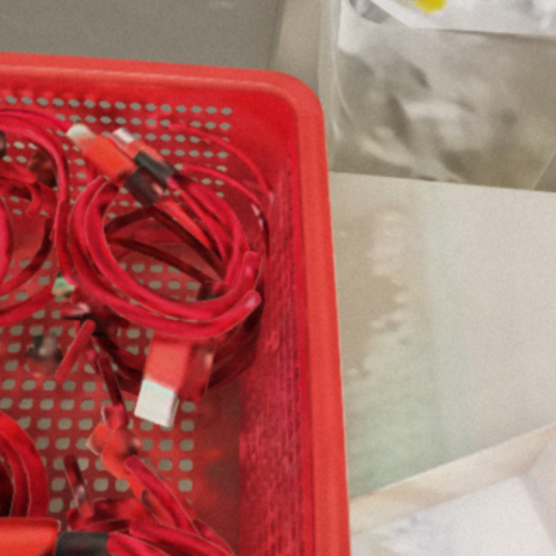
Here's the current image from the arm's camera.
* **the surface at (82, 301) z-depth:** 279 mm
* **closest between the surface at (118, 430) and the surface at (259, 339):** the surface at (118, 430)
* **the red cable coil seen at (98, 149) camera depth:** 275 mm
